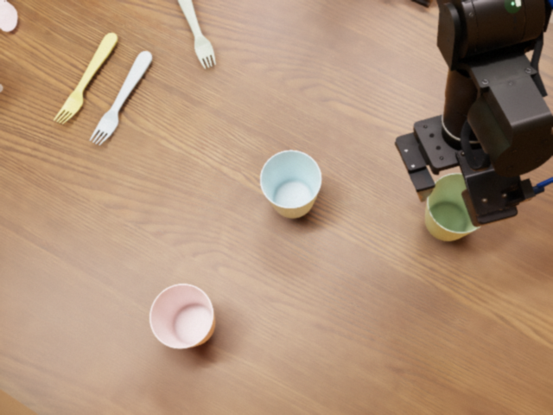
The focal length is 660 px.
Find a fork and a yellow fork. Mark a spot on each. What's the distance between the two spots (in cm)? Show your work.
Fork: at (136, 73), depth ≈ 94.8 cm
Yellow fork: at (71, 105), depth ≈ 94.7 cm
Offset in the image plane ≈ 10.4 cm
Depth offset = 94.8 − 94.7 = 0.1 cm
Distance = √(offset in the image plane² + depth offset²) = √(10.4² + 0.1²) = 10.4 cm
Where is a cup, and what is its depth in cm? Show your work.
Position in the image: (279, 181)
Opposite edges: (275, 210), (304, 153)
Size in pixels = √((304 − 275)² + (210 − 153)²) = 64 px
Actual size ≈ 8.1 cm
Distance = focal length × actual size / size in pixels = 660 × 8.1 / 64 = 83.5 cm
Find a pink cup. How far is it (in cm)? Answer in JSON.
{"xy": [193, 326], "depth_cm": 84.6}
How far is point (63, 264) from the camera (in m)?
0.883
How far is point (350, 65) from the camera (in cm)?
94.3
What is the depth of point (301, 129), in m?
0.919
